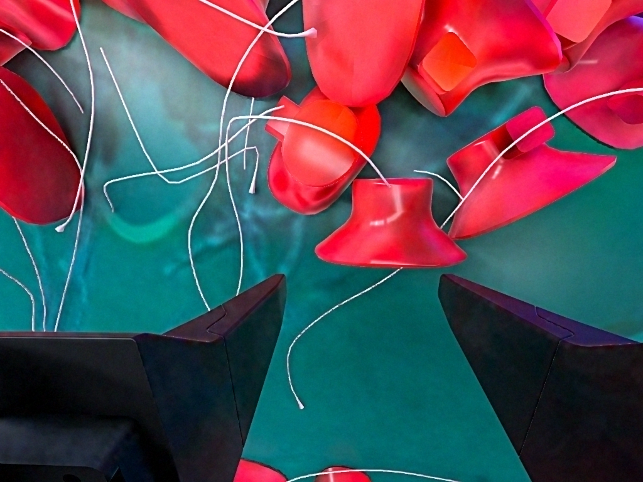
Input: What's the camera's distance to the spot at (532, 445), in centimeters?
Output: 6.4 centimeters
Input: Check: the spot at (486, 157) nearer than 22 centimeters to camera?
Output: yes
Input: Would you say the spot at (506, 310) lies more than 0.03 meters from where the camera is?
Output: yes
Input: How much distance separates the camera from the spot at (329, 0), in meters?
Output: 0.113 meters
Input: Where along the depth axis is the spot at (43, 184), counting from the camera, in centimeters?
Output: 15.3 centimeters
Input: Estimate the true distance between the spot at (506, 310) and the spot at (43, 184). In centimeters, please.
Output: 23.3 centimeters
